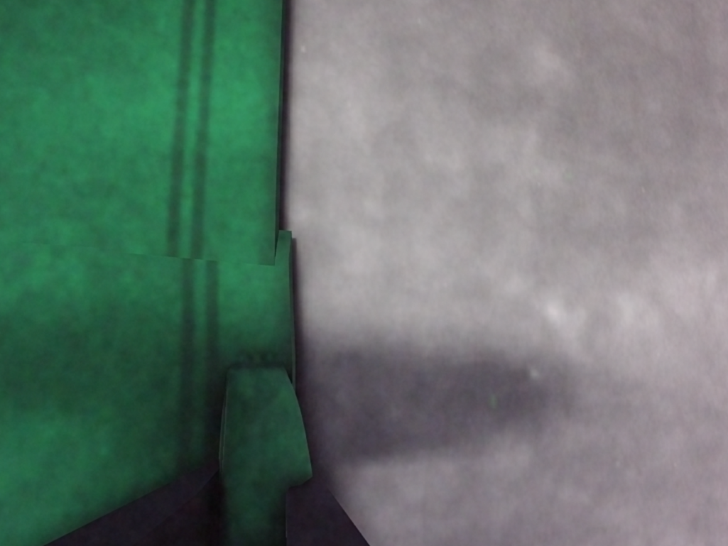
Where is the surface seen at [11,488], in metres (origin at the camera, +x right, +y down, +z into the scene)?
(-0.051, 0.031, 0.070)

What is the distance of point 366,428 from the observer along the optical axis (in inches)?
3.83

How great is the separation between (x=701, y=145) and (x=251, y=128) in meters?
0.138

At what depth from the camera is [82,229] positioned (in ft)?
0.259

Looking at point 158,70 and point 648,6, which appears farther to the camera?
point 648,6

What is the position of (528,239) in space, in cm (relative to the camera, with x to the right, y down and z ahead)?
(4.0, -0.8, 12.1)

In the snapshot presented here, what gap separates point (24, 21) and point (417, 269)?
0.275ft

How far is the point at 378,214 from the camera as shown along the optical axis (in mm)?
106

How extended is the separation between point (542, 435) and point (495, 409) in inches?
0.55

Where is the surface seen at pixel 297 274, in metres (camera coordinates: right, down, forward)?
(-0.013, 0.000, 0.097)

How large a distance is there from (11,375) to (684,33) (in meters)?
0.199

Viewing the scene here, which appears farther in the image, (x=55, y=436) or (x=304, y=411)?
(x=304, y=411)

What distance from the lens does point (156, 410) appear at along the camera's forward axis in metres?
0.079

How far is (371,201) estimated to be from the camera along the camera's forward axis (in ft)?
0.347

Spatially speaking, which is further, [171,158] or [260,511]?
[171,158]

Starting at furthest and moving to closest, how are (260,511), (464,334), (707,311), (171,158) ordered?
(707,311), (464,334), (171,158), (260,511)

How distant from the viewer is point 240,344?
8.6 centimetres

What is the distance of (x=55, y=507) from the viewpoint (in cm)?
7.2

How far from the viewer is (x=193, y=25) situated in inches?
3.61

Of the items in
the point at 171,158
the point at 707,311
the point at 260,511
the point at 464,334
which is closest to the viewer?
the point at 260,511

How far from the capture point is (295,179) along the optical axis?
0.328ft

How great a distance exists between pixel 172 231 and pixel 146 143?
0.016m

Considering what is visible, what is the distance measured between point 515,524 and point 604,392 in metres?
0.039
